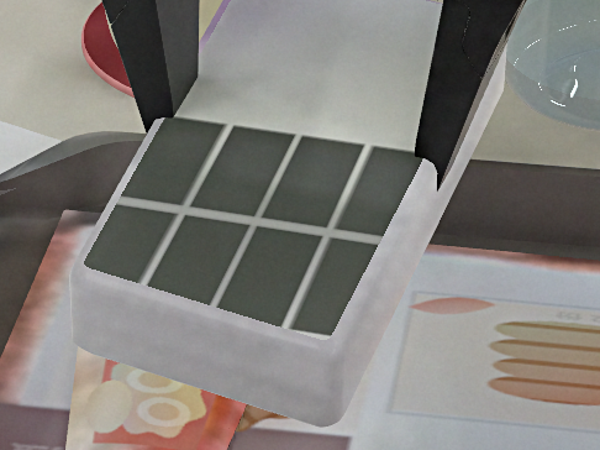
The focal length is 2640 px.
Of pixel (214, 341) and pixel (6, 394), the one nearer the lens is pixel (214, 341).
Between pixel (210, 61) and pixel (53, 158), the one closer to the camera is pixel (210, 61).
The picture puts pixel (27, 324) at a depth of 658 millimetres.
